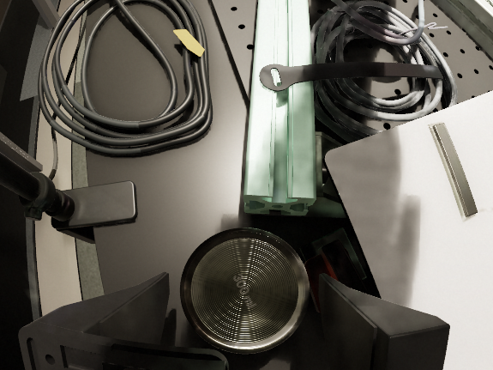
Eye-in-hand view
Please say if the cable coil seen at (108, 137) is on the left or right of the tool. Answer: left
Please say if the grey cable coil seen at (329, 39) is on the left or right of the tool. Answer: right
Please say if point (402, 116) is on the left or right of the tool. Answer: right
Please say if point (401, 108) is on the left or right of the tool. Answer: right
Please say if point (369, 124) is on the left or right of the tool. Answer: right
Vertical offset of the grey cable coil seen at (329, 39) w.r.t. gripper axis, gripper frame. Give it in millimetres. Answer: up: 159 mm
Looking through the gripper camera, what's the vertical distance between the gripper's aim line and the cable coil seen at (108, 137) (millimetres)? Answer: up: 84 mm
